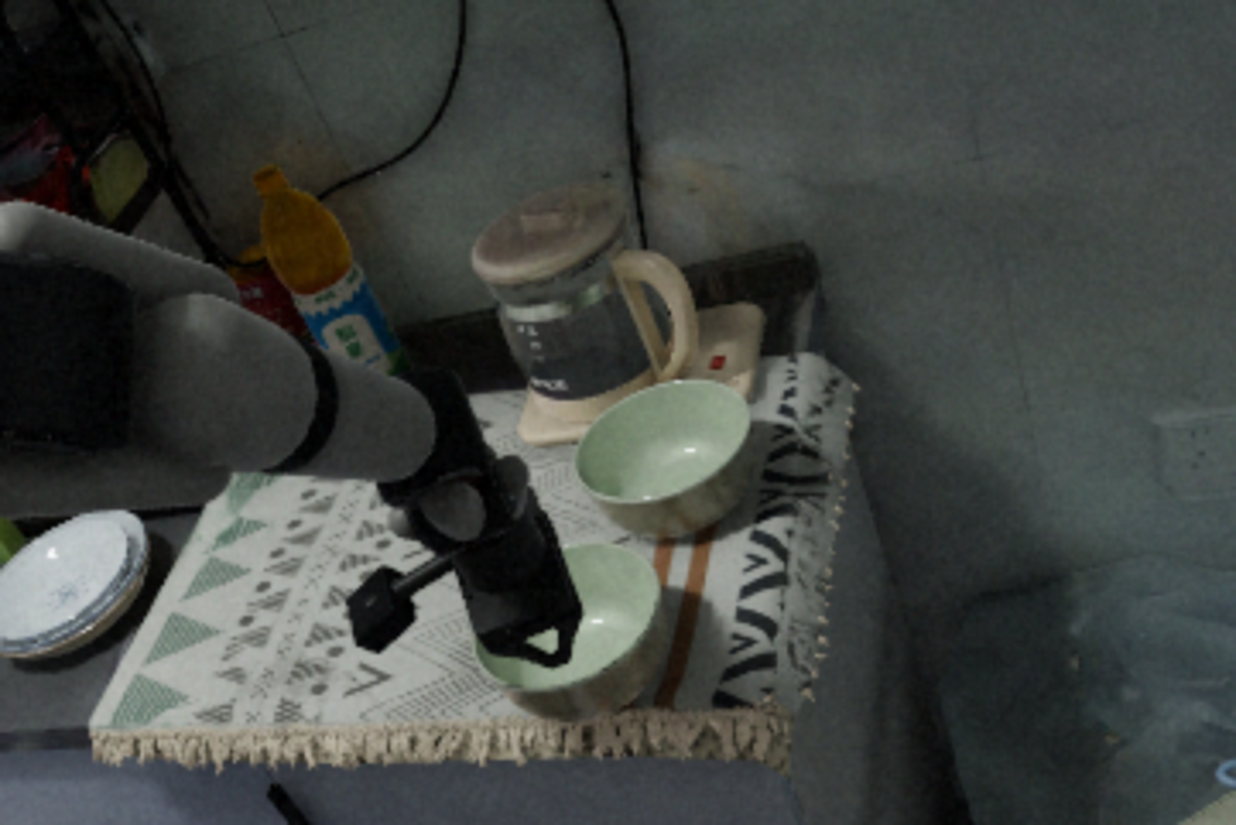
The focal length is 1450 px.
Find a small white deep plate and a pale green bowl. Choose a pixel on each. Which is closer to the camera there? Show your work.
Small white deep plate: at (66, 597), depth ≈ 147.9 cm
Pale green bowl: at (659, 439), depth ≈ 124.4 cm
Comparison: 124.4 < 147.9
Closer: pale green bowl
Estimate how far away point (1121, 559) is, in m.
1.507
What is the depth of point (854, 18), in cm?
118.8
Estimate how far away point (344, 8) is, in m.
1.302
